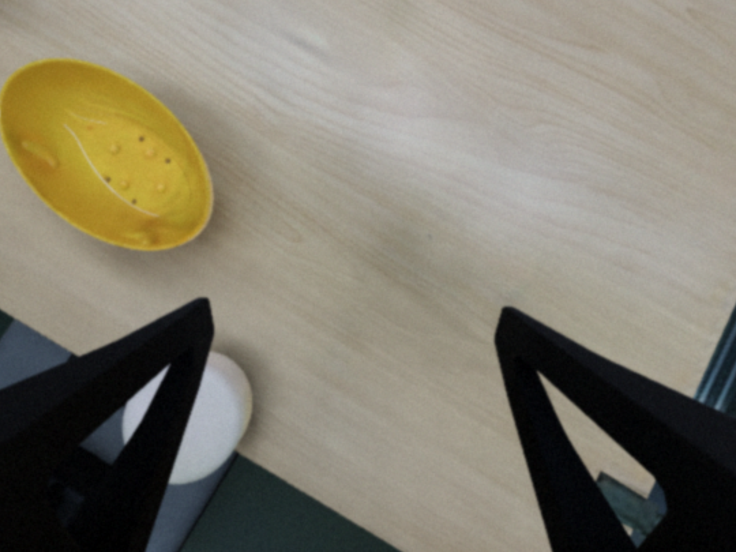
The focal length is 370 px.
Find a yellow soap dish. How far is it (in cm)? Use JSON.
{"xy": [147, 176], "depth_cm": 22.6}
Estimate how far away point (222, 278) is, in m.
0.24
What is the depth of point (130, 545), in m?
0.08
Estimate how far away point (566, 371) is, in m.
0.08
